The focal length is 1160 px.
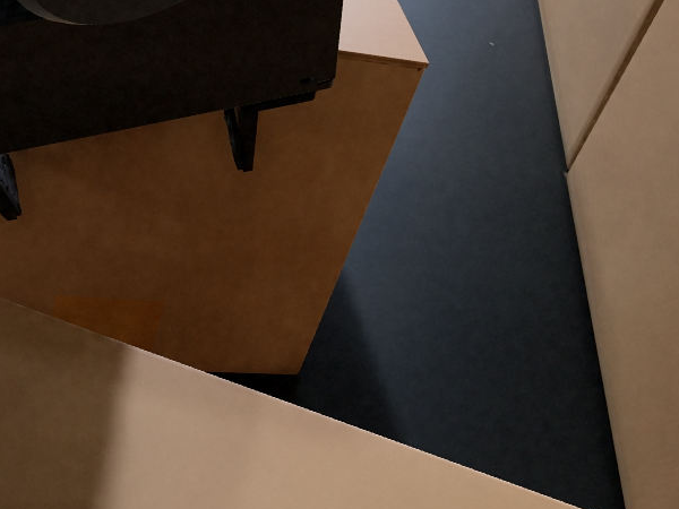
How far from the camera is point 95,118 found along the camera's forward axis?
36.7 centimetres

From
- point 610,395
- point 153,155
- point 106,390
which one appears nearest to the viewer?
point 106,390

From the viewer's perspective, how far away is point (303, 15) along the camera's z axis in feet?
1.092

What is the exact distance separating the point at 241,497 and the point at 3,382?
68mm

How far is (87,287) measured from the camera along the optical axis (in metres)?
0.535

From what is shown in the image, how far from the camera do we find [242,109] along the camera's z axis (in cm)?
39.5

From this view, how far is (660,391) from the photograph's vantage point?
0.607m

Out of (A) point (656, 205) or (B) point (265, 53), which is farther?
(A) point (656, 205)

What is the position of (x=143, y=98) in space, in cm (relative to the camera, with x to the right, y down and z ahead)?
(-6.1, -4.8, 36.1)

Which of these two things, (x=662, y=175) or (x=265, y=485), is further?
(x=662, y=175)

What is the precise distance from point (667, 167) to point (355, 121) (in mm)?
252

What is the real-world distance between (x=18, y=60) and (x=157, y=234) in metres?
0.209

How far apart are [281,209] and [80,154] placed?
0.096 m

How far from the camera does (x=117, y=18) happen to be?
16.9 centimetres

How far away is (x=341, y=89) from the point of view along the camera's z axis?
49.2 centimetres

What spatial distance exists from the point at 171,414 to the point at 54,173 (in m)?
0.208

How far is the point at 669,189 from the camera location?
666 mm

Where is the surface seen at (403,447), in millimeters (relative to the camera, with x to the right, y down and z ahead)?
(18, 54, 326)

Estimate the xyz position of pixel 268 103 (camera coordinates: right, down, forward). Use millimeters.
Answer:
(-24, -51, 395)

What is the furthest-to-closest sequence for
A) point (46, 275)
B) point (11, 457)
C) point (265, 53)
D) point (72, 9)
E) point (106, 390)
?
point (46, 275), point (265, 53), point (106, 390), point (11, 457), point (72, 9)

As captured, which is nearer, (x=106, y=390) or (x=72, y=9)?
(x=72, y=9)

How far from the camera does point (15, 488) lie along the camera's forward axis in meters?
0.276

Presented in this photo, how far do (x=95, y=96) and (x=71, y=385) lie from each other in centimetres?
9.4
